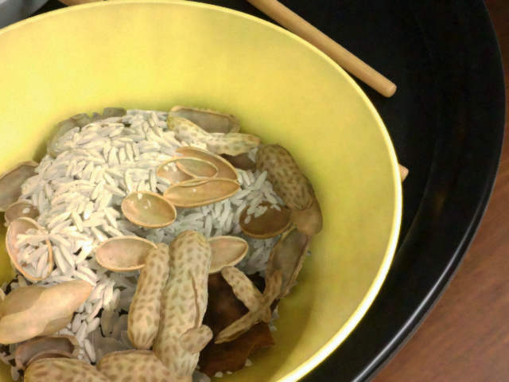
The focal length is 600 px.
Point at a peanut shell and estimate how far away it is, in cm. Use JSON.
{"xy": [146, 332], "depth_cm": 13.9}
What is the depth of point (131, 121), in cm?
18.3
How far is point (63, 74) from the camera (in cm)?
17.7
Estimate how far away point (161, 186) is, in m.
0.165
